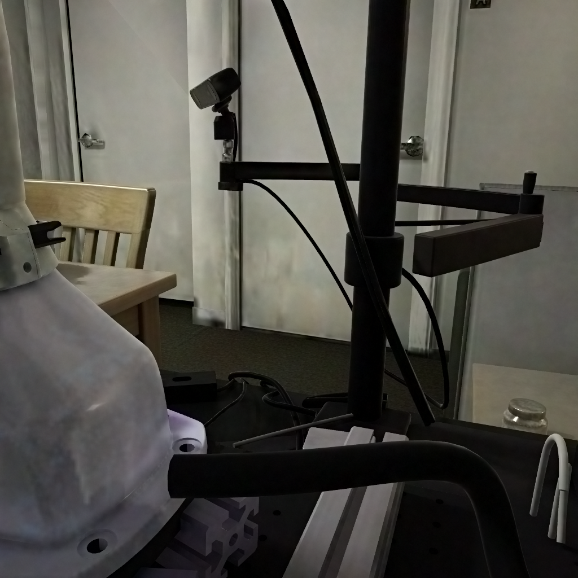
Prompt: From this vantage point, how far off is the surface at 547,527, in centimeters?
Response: 36.5

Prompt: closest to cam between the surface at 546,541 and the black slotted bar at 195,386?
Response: surface at 546,541

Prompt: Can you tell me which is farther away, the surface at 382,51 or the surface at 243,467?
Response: surface at 382,51

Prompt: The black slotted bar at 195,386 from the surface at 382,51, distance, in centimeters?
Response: 34.5

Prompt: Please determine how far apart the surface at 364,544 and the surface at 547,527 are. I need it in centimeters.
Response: 16.7

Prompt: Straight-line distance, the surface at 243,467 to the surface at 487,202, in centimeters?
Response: 48.1

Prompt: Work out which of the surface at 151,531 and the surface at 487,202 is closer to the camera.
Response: surface at 151,531

